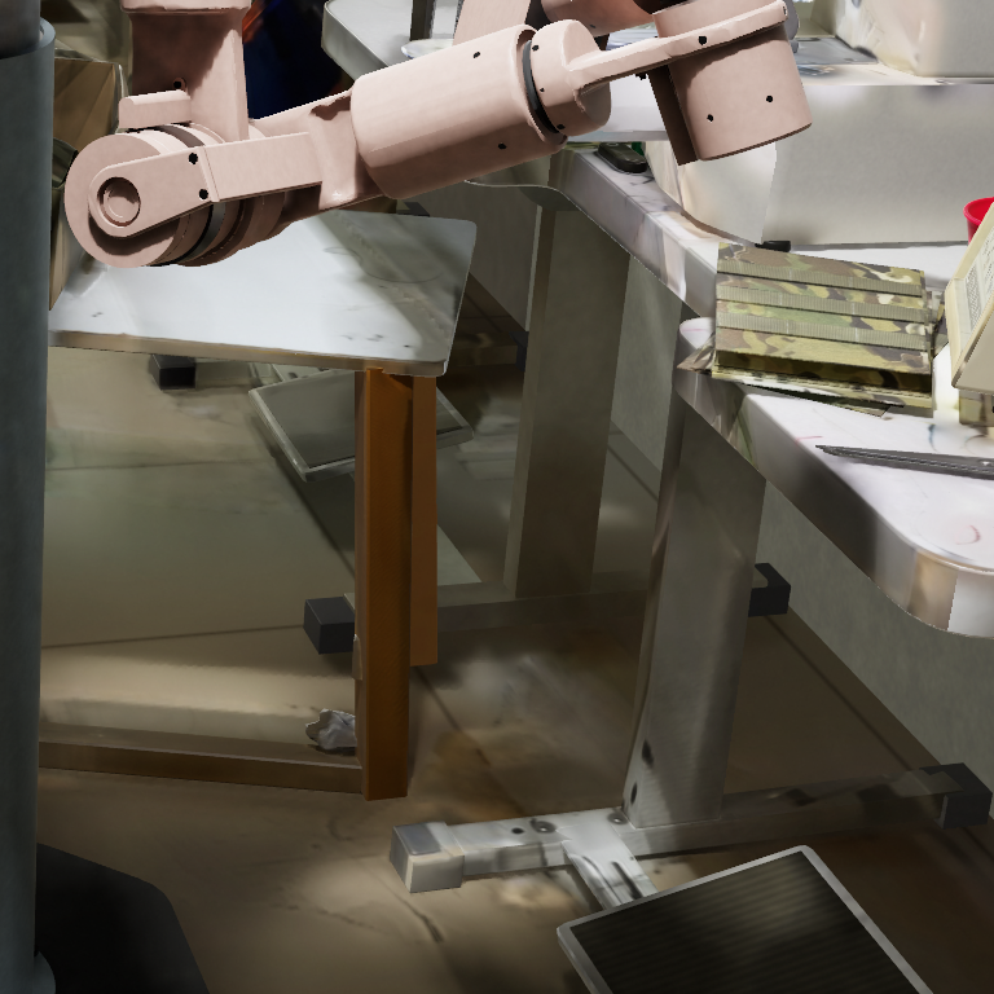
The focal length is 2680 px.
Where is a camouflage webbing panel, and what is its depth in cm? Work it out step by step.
Position in the image: (790, 304)
Endpoints: (717, 295), (923, 320)
Apparent size = sqrt((923 - 717)^2 + (320 - 295)^2) = 208 px
Real size ≈ 12.7 cm
Depth = focal length * real size / apparent size = 2680 * 12.7 / 208 = 163.6 cm
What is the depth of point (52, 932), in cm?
218.0
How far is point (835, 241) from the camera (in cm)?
183.3
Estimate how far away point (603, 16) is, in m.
1.364
